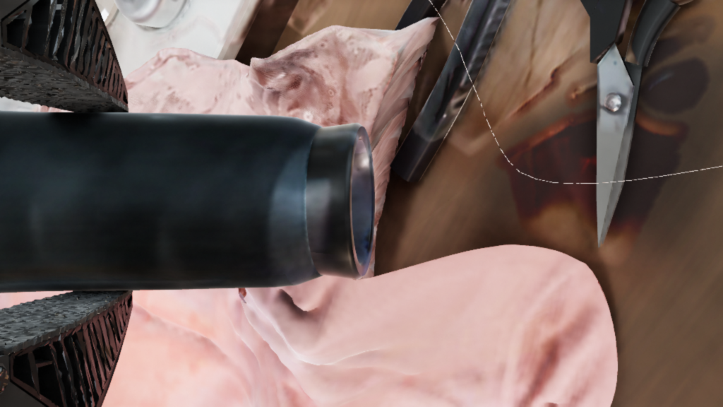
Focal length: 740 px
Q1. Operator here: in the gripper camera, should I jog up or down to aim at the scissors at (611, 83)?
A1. Up

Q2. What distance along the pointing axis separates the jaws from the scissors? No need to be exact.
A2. Approximately 0.17 m

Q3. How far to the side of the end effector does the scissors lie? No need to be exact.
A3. Right 0.16 m

